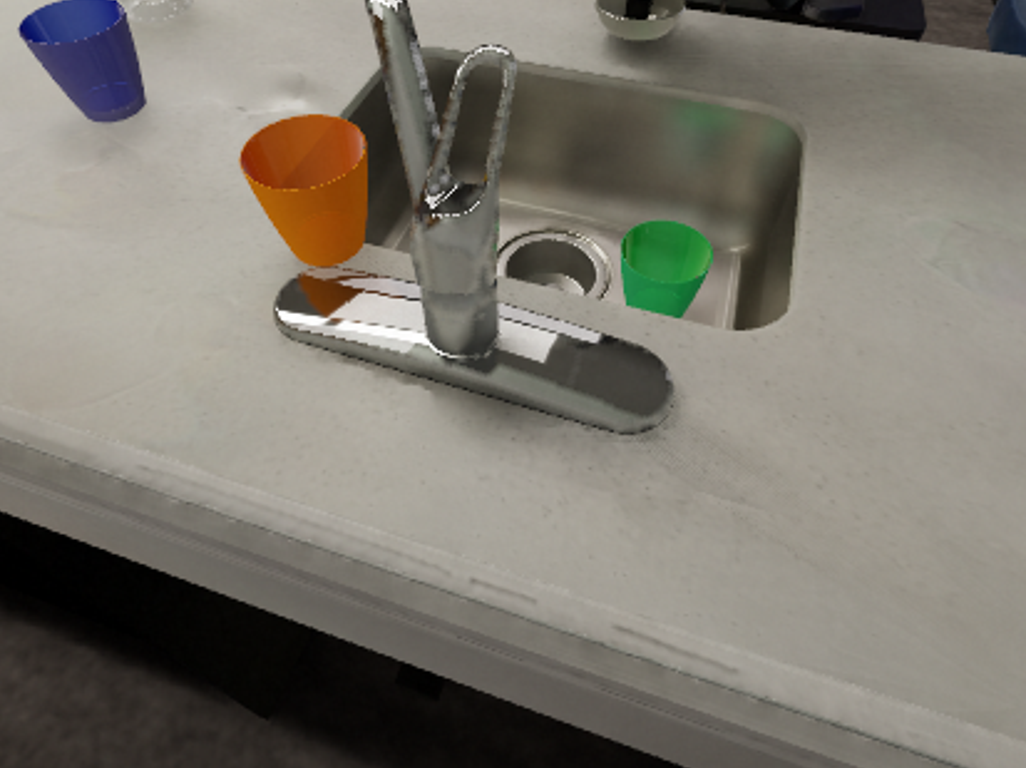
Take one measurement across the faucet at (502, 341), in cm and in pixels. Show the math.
True size ≈ 25.0 cm
Opposite edges: (291, 280), (673, 390)
Size in the image = √((673 − 291)² + (390 − 280)²) = 398 px
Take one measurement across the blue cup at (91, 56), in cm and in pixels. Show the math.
True size ≈ 7.1 cm
Opposite edges: (57, 83), (128, 29)
Size in the image = √((128 − 57)² + (83 − 29)²) = 89 px
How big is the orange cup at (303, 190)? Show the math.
True size ≈ 9.5 cm
Opposite edges: (303, 114), (303, 260)
Size in the image = 260 − 114 = 146 px
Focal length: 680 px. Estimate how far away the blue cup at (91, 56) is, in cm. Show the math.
Depth = focal length × true size / size in the image = 680 × 7.1 / 89 = 54.2 cm
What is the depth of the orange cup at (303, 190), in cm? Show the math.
Depth = focal length × true size / size in the image = 680 × 9.5 / 146 = 44.2 cm
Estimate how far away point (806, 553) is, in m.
0.34
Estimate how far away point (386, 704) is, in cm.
106.8
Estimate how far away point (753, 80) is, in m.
0.61
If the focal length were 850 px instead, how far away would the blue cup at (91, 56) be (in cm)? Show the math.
Depth = focal length × true size / size in the image = 850 × 7.1 / 89 = 67.8 cm
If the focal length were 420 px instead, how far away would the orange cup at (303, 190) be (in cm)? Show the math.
Depth = focal length × true size / size in the image = 420 × 9.5 / 146 = 27.3 cm
